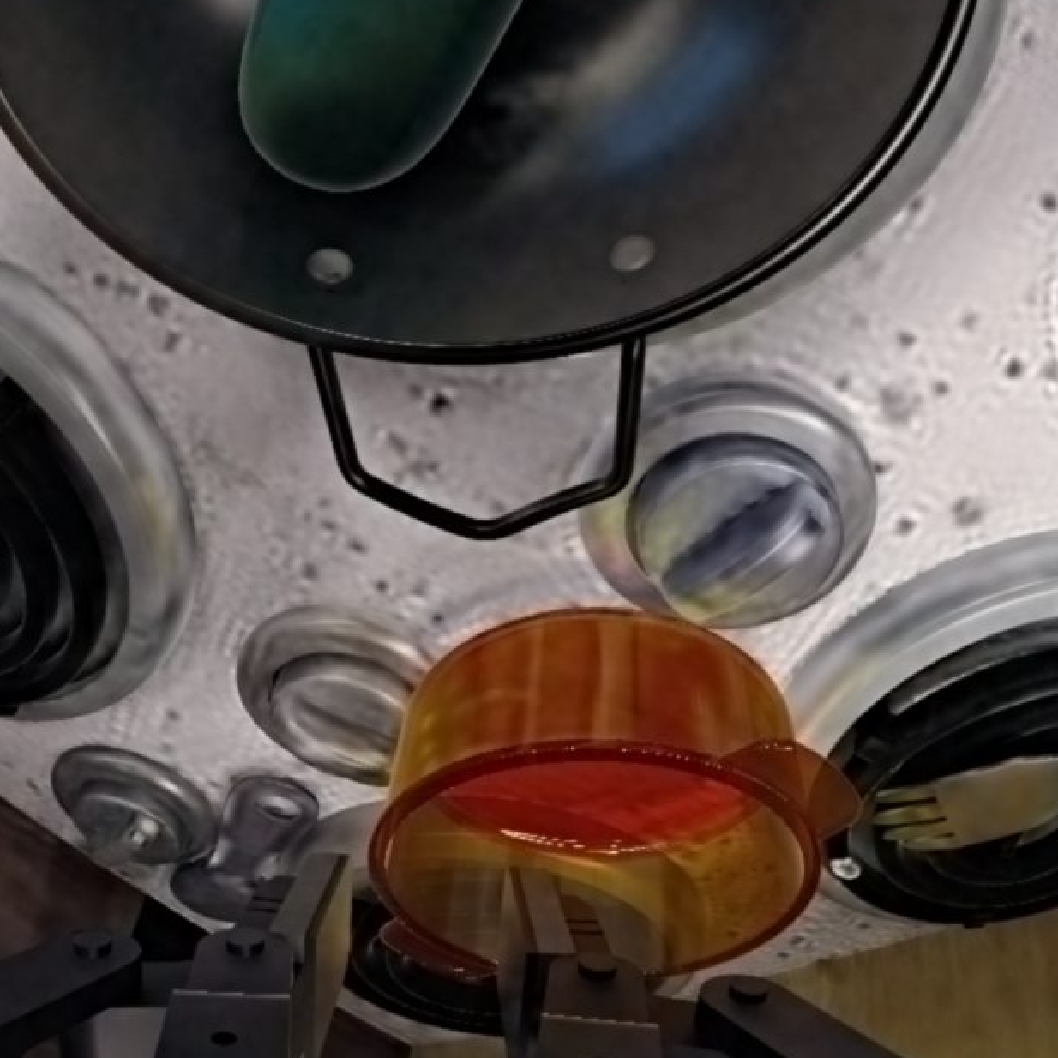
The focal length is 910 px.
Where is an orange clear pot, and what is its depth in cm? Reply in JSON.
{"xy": [707, 863], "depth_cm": 20.0}
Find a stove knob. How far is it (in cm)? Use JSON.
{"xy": [727, 527], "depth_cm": 14.6}
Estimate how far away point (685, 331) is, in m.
0.123
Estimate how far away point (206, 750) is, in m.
0.236
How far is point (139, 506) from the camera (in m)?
0.164
